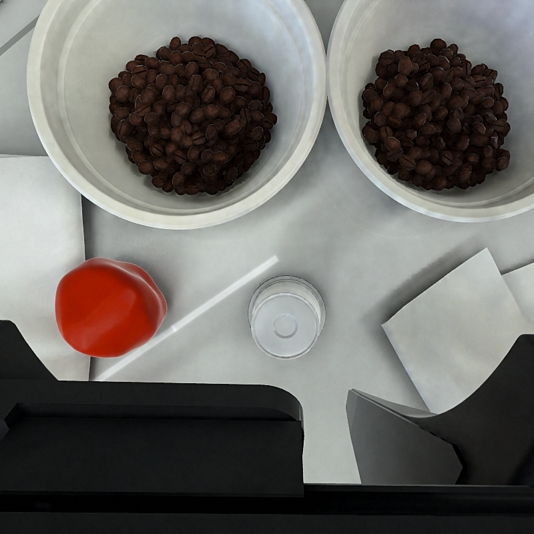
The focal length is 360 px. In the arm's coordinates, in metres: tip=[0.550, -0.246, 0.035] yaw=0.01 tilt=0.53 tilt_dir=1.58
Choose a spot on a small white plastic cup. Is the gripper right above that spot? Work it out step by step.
Small white plastic cup: at (286, 308)
Going straight down, the gripper lands at: (276, 350)
Offset right in the image ≈ 0.005 m
Offset up in the image ≈ 0.033 m
Image right, in the arm's axes = (cos(yaw), sin(yaw)) = (cos(0.01), sin(0.01)) = (1.000, 0.010)
Image up, in the arm's axes = (-sin(yaw), cos(yaw)) = (-0.010, 1.000)
Move = offset right × image right + offset up × image up = 0.005 × (1.000, 0.010) + 0.033 × (-0.010, 1.000) = (0.005, 0.033) m
Goal = tip + move = (0.550, -0.246) + (0.005, 0.033) = (0.555, -0.213) m
Length of the move = √(0.005² + 0.033²) = 0.033 m
Lined up (within 0.02 m)? 0.033 ≥ 0.02, so no
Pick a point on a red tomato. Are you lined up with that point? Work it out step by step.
Red tomato: at (89, 306)
Going straight down, the gripper lands at: (276, 350)
Offset right in the image ≈ -0.097 m
Offset up in the image ≈ 0.032 m
Image right, in the arm's axes = (cos(yaw), sin(yaw)) = (cos(0.01), sin(0.01)) = (1.000, 0.010)
Image up, in the arm's axes = (-sin(yaw), cos(yaw)) = (-0.010, 1.000)
Move = offset right × image right + offset up × image up = -0.097 × (1.000, 0.010) + 0.032 × (-0.010, 1.000) = (-0.097, 0.031) m
Goal = tip + move = (0.550, -0.246) + (-0.097, 0.031) = (0.453, -0.215) m
Length of the move = √((-0.097)² + 0.031²) = 0.102 m
Lined up (within 0.02 m)? 0.102 ≥ 0.02, so no
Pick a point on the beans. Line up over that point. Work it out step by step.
Beans: at (387, 153)
Going straight down, the gripper lands at: (276, 350)
Offset right in the image ≈ 0.063 m
Offset up in the image ≈ 0.126 m
Image right, in the arm's axes = (cos(yaw), sin(yaw)) = (cos(0.01), sin(0.01)) = (1.000, 0.010)
Image up, in the arm's axes = (-sin(yaw), cos(yaw)) = (-0.010, 1.000)
Move = offset right × image right + offset up × image up = 0.063 × (1.000, 0.010) + 0.126 × (-0.010, 1.000) = (0.062, 0.127) m
Goal = tip + move = (0.550, -0.246) + (0.062, 0.127) = (0.612, -0.119) m
Length of the move = √(0.062² + 0.127²) = 0.141 m
Lined up already (within 0.02 m)? 0.141 ≥ 0.02, so no
